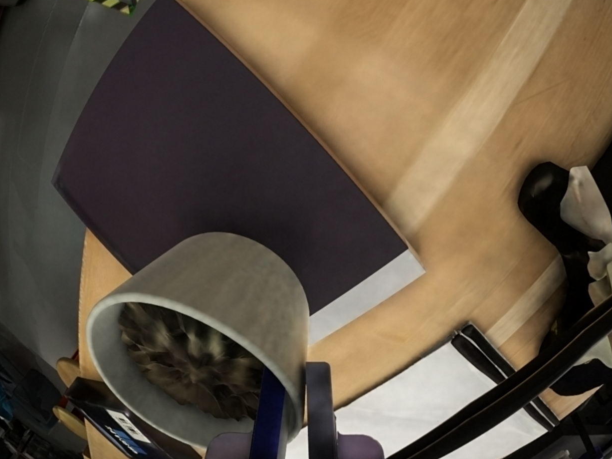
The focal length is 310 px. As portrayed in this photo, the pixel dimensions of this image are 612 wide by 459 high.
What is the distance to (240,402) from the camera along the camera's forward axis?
0.112 metres

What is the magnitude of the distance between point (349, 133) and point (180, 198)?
0.319 feet

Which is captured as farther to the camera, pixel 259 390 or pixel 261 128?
pixel 261 128

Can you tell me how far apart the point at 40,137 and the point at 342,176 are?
75.50 inches

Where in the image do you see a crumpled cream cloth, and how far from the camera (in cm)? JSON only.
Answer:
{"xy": [585, 208], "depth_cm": 12.0}

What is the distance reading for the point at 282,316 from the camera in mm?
94

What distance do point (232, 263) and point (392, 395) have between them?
0.208 metres

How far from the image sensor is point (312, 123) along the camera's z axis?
0.506 ft

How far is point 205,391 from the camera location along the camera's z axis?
0.358 feet

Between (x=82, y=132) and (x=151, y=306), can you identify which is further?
(x=82, y=132)

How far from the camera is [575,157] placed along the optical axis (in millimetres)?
139

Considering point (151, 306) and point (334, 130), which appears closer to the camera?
point (151, 306)

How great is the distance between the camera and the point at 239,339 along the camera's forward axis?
0.072m

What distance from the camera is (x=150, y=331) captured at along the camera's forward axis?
9.6cm

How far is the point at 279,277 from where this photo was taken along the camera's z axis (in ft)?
0.363

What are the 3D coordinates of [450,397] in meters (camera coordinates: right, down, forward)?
(0.130, 0.151, 0.225)

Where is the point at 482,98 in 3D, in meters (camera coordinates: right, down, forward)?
(0.096, -0.072, 0.137)

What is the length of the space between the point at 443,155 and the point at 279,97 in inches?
3.64
